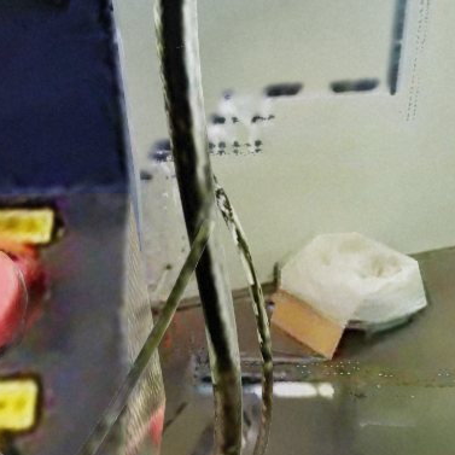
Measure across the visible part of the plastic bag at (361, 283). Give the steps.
Real size ≈ 36.0 cm
Edges: (297, 253), (417, 310)
Size in pixels = √((417 - 297)² + (310 - 253)²) = 133 px
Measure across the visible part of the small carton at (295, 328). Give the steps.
Real size ≈ 17.9 cm
Edges: (271, 317), (336, 347)
Size in pixels = √((336 - 271)² + (347 - 317)²) = 72 px
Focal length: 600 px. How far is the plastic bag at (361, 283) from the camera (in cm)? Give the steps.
Depth = focal length × real size / size in pixels = 600 × 36.0 / 133 = 162.4 cm
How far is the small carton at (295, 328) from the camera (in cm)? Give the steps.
Depth = focal length × real size / size in pixels = 600 × 17.9 / 72 = 149.2 cm
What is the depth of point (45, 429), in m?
0.211
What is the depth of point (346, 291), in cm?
151.2
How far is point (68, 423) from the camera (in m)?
0.211
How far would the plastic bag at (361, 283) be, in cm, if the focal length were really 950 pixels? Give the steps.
Depth = focal length × real size / size in pixels = 950 × 36.0 / 133 = 257.1 cm
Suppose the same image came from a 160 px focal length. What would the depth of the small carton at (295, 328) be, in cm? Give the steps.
Depth = focal length × real size / size in pixels = 160 × 17.9 / 72 = 39.8 cm
